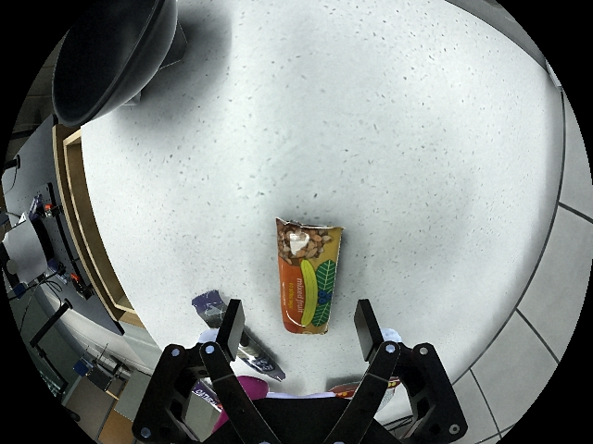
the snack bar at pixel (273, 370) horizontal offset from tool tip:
Left 1.2 inches
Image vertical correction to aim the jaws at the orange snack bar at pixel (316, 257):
Up
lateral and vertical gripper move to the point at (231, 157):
Left 1.9 inches / up 3.7 inches
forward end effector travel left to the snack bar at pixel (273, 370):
0.5 inches
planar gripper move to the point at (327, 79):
Right 0.7 inches / up 5.8 inches
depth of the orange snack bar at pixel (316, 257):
5.1 inches
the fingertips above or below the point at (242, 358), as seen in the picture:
Above
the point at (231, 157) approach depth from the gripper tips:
1.3 inches
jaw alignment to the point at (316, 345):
Right 0.8 inches / down 4.1 inches
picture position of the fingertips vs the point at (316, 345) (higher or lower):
Higher
